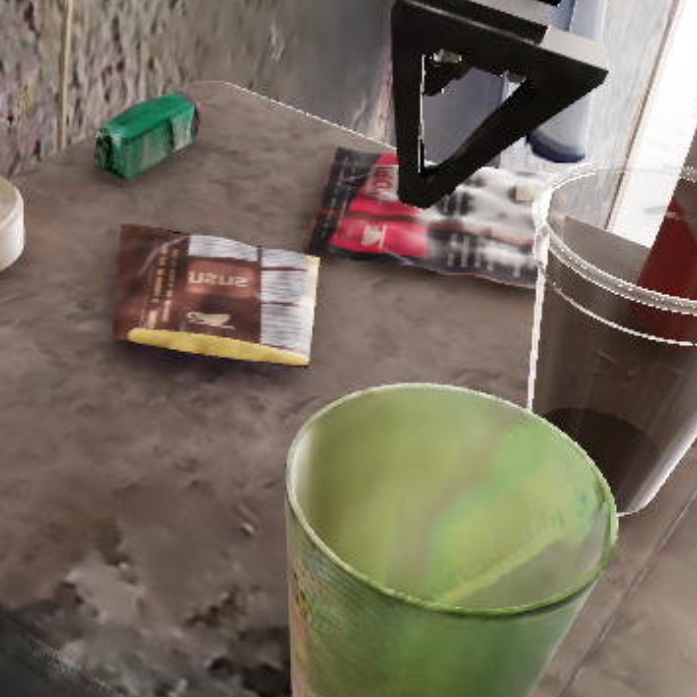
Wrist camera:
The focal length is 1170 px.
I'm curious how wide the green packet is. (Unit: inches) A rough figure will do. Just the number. 1
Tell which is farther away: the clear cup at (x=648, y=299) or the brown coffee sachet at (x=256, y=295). brown coffee sachet
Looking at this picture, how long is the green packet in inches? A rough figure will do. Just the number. 2
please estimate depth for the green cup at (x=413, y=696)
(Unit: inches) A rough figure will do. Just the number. 9
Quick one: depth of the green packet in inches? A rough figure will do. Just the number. 19
